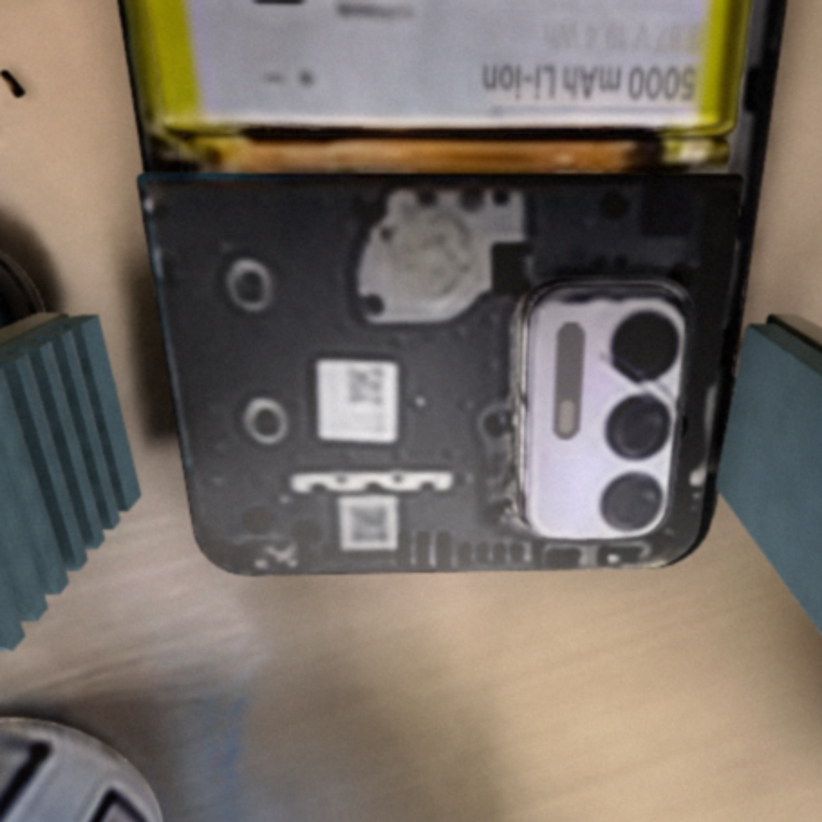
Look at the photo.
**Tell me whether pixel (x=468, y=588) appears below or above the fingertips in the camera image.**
Below.

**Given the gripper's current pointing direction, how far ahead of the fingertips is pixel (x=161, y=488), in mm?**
9

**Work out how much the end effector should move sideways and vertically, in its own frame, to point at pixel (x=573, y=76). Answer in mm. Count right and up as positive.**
17, 37

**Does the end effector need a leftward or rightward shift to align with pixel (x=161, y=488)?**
left

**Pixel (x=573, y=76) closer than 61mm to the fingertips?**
Yes.

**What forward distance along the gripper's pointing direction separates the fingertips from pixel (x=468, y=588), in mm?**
7

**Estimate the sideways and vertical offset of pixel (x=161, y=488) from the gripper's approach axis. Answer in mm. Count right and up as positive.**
-39, -16

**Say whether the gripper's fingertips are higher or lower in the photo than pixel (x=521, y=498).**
Higher.

